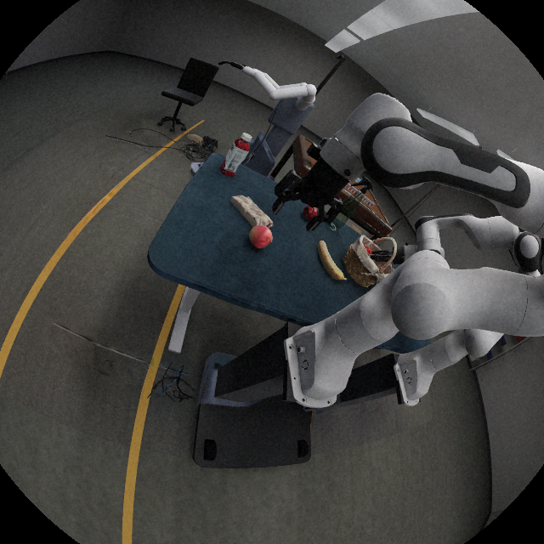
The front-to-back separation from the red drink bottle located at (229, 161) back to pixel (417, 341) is 0.159m.
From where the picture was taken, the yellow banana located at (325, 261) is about 0.824m away.
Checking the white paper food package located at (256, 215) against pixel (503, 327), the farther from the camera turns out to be the white paper food package located at (256, 215).
